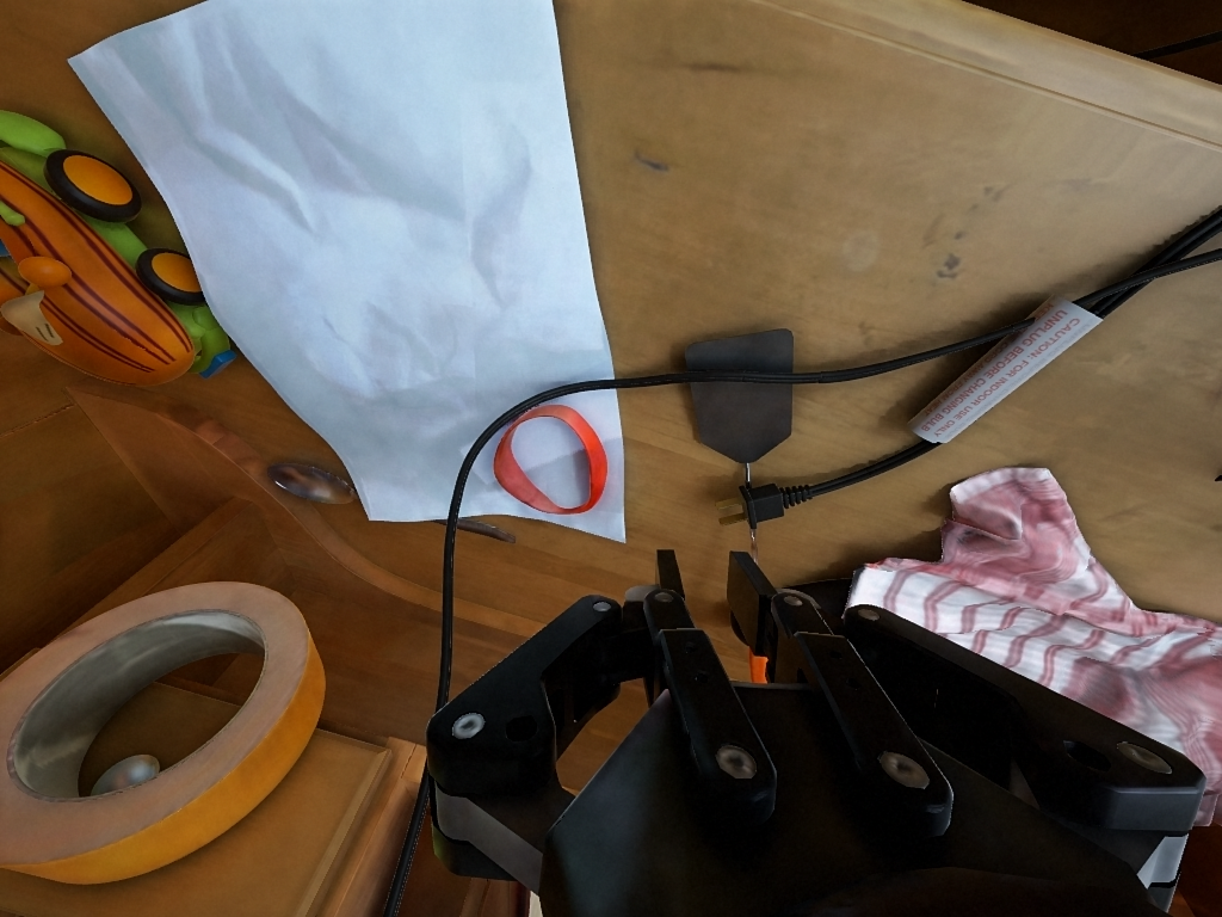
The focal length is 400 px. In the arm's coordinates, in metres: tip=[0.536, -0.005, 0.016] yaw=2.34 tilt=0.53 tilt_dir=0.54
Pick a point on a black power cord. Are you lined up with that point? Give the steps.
Black power cord: pixel (1057, 320)
Where the gripper would land: (701, 438)
Error right in the picture ≈ 0.126 m
Error up in the picture ≈ 0.081 m
Picture right, in the arm's axes = (cos(yaw), sin(yaw)) = (cos(2.34), sin(2.34)) = (-0.696, 0.718)
Picture up, in the arm's axes = (-sin(yaw), cos(yaw)) = (-0.718, -0.696)
Move = error right × picture right + error up × picture up = 0.126 × (-0.696, 0.718) + 0.081 × (-0.718, -0.696) = (-0.146, 0.034) m
New position = tip + move = (0.536, -0.005) + (-0.146, 0.034) = (0.390, 0.029) m
Distance to move = √((-0.146)² + 0.034²) = 0.150 m
Lined up (within 0.02 m)? 0.150 ≥ 0.02, so no
